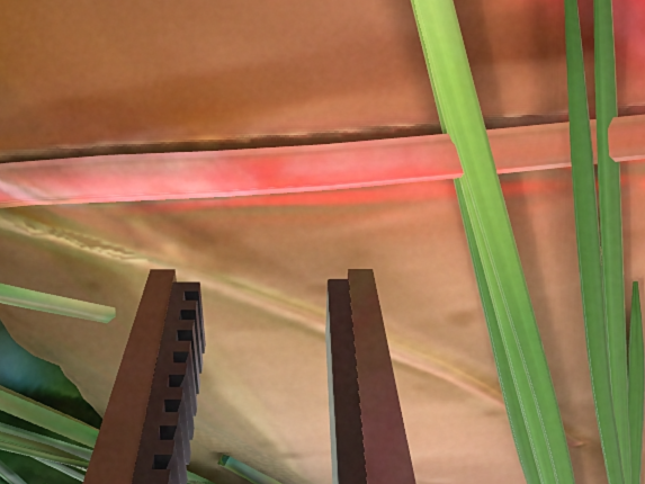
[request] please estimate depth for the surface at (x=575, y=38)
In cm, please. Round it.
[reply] Looks like 13 centimeters.
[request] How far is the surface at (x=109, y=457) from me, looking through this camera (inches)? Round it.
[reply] I'd estimate 3 inches.
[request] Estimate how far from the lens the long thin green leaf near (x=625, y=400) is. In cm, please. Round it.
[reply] Roughly 22 centimeters from the viewpoint.
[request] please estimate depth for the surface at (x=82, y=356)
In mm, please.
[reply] Maybe 212 millimeters.
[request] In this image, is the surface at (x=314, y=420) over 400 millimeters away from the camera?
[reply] No
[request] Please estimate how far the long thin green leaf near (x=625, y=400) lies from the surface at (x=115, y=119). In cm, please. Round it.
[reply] The distance is about 16 centimeters.
